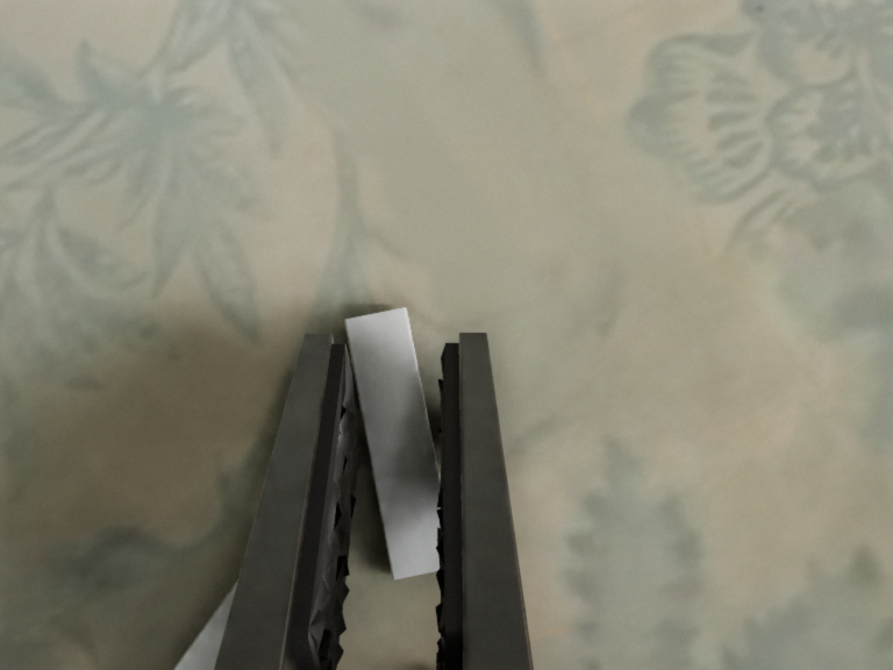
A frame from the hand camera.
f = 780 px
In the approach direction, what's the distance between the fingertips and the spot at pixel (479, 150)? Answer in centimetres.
Looks like 4.1 cm.
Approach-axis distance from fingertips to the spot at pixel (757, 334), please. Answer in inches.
0.6 in from the fingertips.
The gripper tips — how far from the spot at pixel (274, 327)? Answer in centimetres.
The gap is 2.7 cm.
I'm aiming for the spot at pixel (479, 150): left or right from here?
Right, as far as I can tell.
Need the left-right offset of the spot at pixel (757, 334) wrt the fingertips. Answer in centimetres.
Best guess: 6.0 cm to the right.
